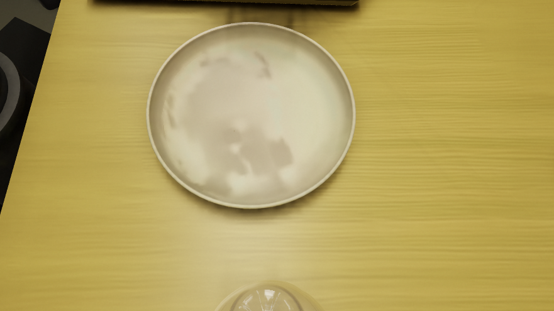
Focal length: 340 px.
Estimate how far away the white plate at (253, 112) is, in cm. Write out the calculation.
True size ≈ 21.3 cm
Opposite edges: (146, 115), (355, 115)
Size in pixels = 355 - 146 = 209 px
Depth = focal length * true size / size in pixels = 340 * 21.3 / 209 = 34.7 cm
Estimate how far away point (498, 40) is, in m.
0.422
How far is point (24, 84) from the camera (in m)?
0.408
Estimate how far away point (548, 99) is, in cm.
38.7
